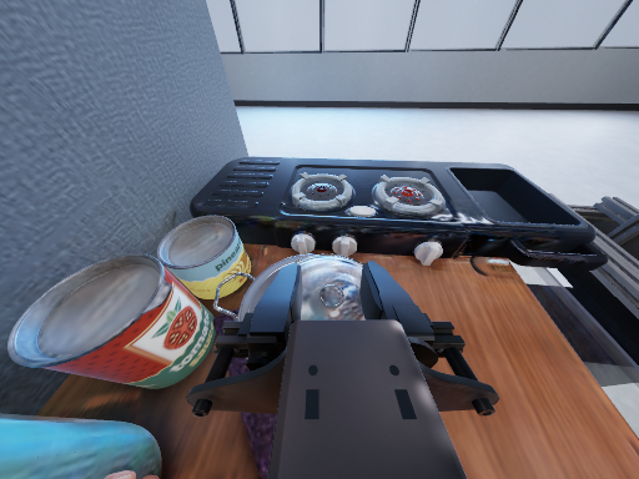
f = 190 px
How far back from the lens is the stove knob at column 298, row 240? about 20.9 cm
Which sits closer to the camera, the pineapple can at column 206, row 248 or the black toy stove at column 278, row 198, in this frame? the pineapple can
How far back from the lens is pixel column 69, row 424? about 7.5 cm
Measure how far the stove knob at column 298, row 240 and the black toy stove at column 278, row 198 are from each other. about 6.9 cm
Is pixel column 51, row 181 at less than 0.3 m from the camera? yes
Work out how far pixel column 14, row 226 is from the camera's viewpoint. about 12.6 cm
